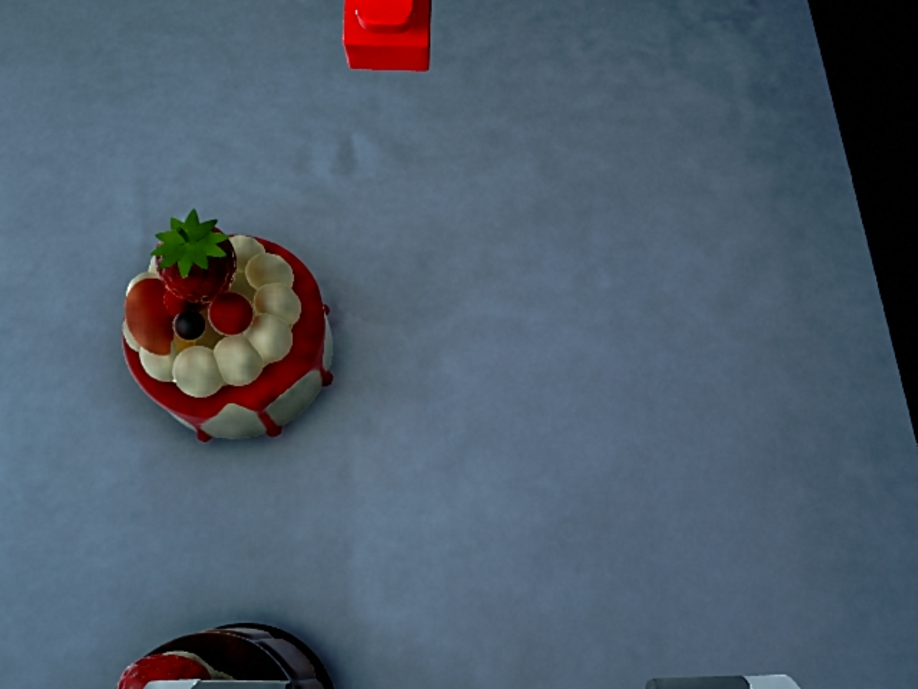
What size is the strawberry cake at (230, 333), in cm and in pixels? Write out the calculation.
Real size ≈ 7.0 cm
Edges: (150, 262), (309, 403)
Apparent size = √((309 − 150)² + (403 − 262)²) = 213 px
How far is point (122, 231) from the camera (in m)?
0.301
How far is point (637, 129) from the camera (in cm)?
32.4
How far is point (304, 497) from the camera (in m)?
0.261
